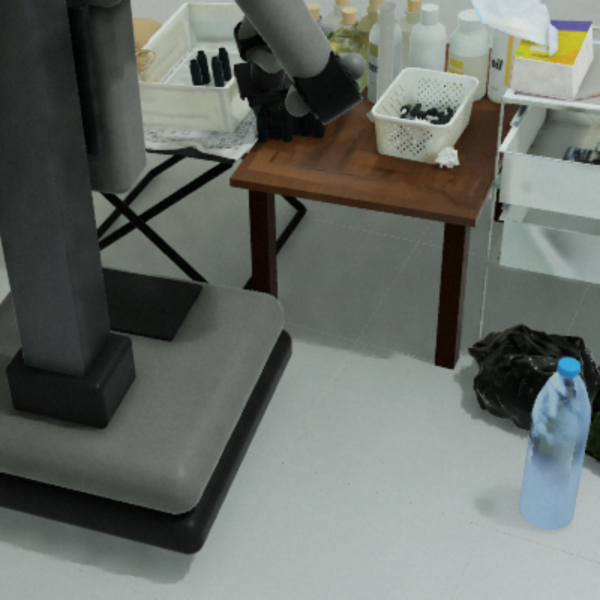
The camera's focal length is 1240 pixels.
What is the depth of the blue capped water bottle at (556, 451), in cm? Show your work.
Real span ≈ 7.6 cm
Opposite edges: (528, 447), (583, 455)
Span in the image = √((583 − 528)² + (455 − 447)²) = 56 px
Distance = focal length × real span / span in the image = 1240 × 7.6 / 56 = 168.3 cm
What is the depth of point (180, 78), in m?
2.364
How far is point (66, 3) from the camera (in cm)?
158.2
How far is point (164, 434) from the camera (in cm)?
182.0
